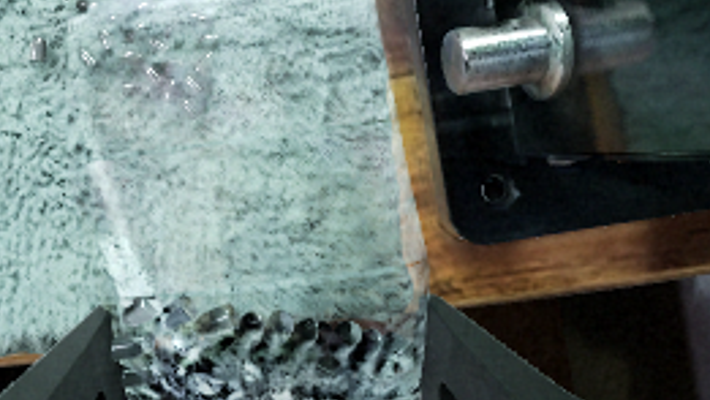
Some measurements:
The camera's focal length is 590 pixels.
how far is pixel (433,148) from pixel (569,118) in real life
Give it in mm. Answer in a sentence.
Between pixel (569,118) and pixel (433,148), the distance is 41 mm.

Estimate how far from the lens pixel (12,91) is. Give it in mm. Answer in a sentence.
The photo places pixel (12,91) at a depth of 158 mm.

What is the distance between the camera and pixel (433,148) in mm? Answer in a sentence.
The depth at pixel (433,148) is 181 mm.

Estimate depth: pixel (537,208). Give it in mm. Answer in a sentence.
From the viewpoint of this photo, pixel (537,208) is 184 mm away.

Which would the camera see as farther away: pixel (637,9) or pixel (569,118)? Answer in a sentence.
When pixel (637,9) and pixel (569,118) are compared by camera distance, the farther is pixel (569,118).

